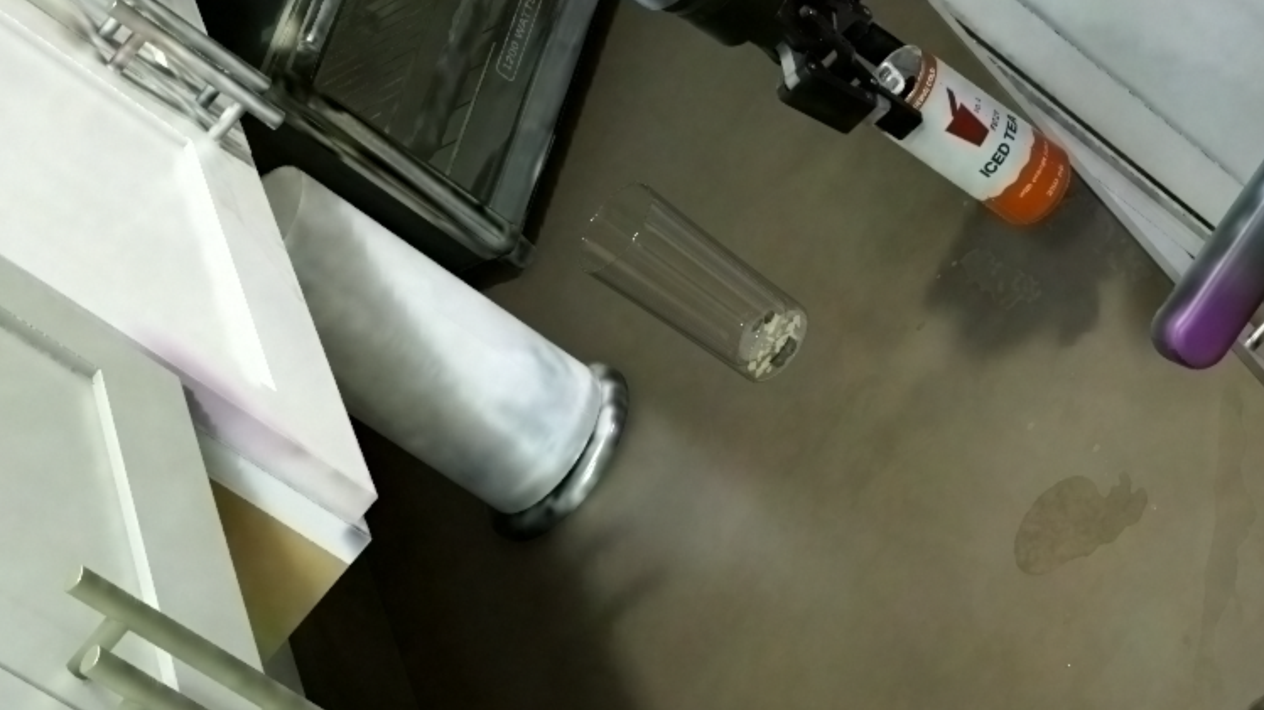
[INFO] the paper towel holder at <547, 511> camera range: 2.61 metres
[INFO] the clear glass at <729, 312> estimated length: 0.17 metres
[INFO] the clear glass at <729, 312> real width: 0.07 metres
